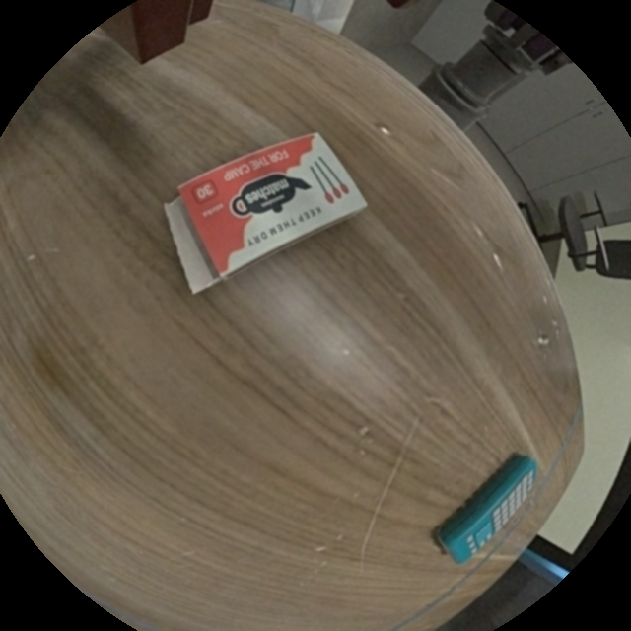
measured depth of the teal handheld gadget near (478,511) (m): 0.098
point (177,418) observed depth (m): 0.075
point (129,491) range from camera (m): 0.067
sensor-to-point (325,79) distance (m): 0.089
point (316,237) depth (m): 0.087
depth to point (392,375) (m): 0.095
